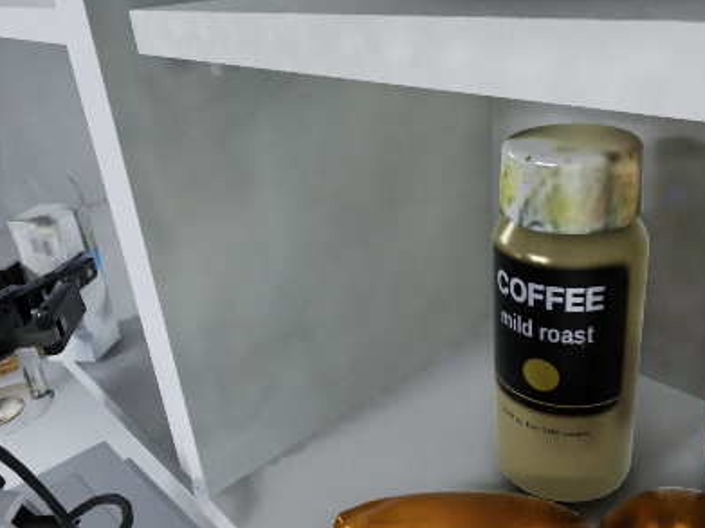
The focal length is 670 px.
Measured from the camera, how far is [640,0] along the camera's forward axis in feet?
0.51

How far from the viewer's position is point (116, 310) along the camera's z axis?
2.021 ft

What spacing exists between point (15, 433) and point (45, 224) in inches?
51.97

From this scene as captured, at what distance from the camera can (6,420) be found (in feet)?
5.42

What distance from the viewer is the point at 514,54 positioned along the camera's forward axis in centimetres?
14.8

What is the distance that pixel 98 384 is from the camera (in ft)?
1.68

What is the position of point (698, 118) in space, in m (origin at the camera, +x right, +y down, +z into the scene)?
(0.065, -0.027, 0.122)

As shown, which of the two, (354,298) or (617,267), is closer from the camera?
(617,267)

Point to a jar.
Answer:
(550, 446)

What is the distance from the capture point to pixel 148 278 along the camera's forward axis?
33.5 cm

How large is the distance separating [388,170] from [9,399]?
162.9 centimetres

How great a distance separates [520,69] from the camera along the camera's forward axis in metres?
0.15

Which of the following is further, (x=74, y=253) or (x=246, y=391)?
(x=74, y=253)

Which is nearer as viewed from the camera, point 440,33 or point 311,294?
point 440,33

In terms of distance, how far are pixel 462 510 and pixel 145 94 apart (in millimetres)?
234

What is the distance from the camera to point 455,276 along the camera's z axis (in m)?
0.49

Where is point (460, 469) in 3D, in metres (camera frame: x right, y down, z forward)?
(0.063, 0.118, 0.386)

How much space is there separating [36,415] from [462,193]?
4.956ft
